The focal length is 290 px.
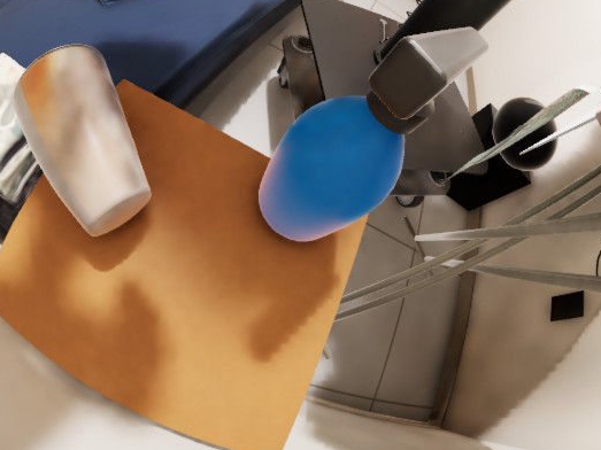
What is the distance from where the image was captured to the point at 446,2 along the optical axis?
0.447 m

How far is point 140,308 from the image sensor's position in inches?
7.54

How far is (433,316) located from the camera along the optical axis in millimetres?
1003

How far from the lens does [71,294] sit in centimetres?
17.2

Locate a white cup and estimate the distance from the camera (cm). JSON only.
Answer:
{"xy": [83, 109], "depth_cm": 14.1}

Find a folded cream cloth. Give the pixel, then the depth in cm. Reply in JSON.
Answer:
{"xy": [7, 178], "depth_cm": 24.9}

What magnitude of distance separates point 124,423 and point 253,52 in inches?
33.89

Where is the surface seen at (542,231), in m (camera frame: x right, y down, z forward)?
(0.344, 0.016, 0.311)

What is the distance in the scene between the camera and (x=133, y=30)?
1.387 feet

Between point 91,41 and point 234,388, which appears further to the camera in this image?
point 91,41

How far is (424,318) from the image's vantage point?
985 millimetres

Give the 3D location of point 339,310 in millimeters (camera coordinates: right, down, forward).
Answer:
(121, 271, 881)

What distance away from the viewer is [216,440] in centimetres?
18.0

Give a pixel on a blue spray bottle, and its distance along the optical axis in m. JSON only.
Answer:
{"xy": [333, 139], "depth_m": 0.142}

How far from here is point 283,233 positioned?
0.764 feet

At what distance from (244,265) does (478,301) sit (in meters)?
1.087

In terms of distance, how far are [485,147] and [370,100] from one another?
3.467 ft

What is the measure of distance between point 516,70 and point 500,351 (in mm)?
1525

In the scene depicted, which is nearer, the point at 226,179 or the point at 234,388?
the point at 234,388
